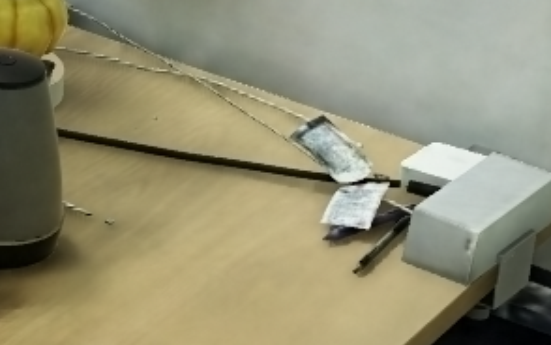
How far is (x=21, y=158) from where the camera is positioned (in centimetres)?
368.5

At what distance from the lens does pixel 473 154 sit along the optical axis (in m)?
3.997

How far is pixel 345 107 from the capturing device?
13.611 feet

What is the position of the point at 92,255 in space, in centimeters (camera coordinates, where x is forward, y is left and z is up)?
(377.2, 17.7, -8.1)

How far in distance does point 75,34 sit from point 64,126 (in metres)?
0.226

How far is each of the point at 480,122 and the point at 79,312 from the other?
23.51 inches

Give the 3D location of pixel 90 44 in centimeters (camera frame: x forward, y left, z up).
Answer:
(420.1, 19.9, 13.9)

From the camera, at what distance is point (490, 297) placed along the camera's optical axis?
388.8cm

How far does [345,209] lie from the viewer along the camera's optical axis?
3890mm

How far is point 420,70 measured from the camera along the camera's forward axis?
4085 millimetres

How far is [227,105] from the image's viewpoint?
4104 mm

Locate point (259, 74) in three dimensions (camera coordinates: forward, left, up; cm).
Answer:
(418.8, 1.7, 10.6)

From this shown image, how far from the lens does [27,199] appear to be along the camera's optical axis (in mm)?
3700

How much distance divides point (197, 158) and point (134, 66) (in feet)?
0.728

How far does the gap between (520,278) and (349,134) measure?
0.284 m

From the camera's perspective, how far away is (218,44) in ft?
13.780

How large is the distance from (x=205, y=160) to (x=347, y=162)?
148 mm
